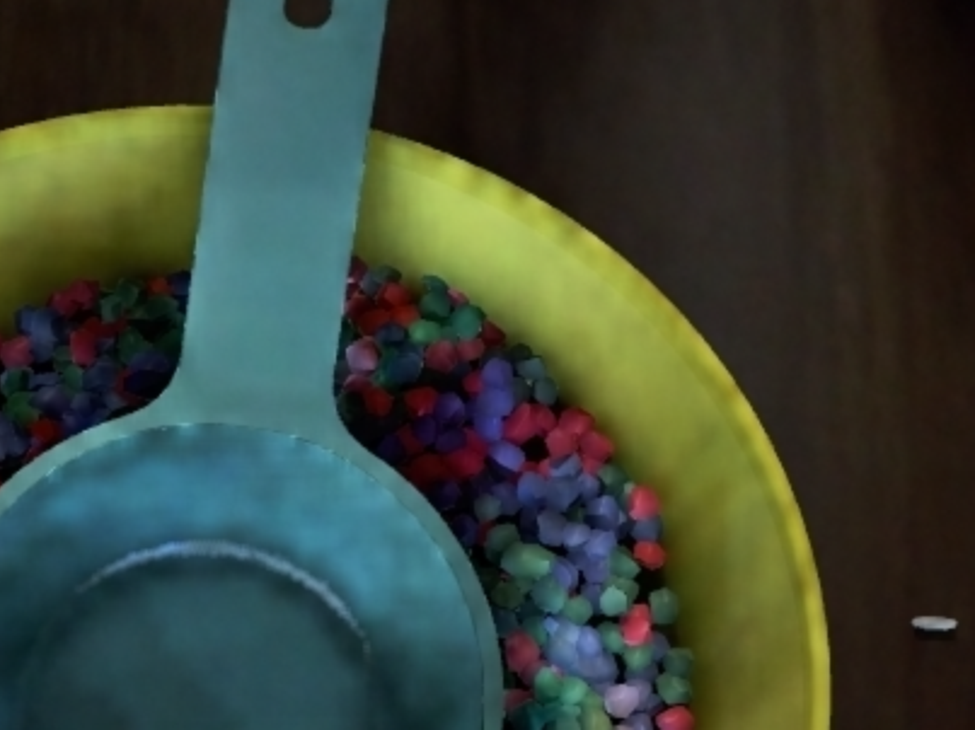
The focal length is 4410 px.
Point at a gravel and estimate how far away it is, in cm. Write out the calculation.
Location: (511, 578)
Opposite edges: (448, 392), (573, 550)
Size in the image = √((573 − 448)² + (550 − 392)²) = 201 px
True size ≈ 2.9 cm
Depth = focal length × true size / size in the image = 4410 × 2.9 / 201 = 63.6 cm
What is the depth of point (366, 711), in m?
0.638
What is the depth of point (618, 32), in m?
0.717
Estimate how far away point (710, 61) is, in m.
0.715
